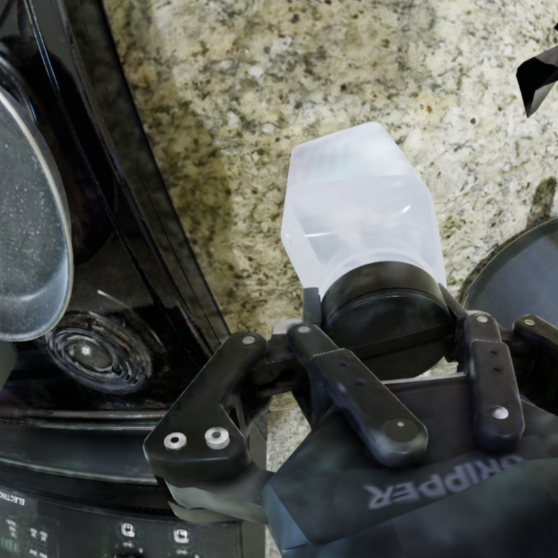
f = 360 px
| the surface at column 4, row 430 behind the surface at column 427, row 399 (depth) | 40.8 centimetres |
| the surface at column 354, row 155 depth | 19.6 centimetres |
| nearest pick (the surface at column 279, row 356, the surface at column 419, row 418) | the surface at column 419, row 418 |
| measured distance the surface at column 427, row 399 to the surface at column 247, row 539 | 35.8 centimetres |
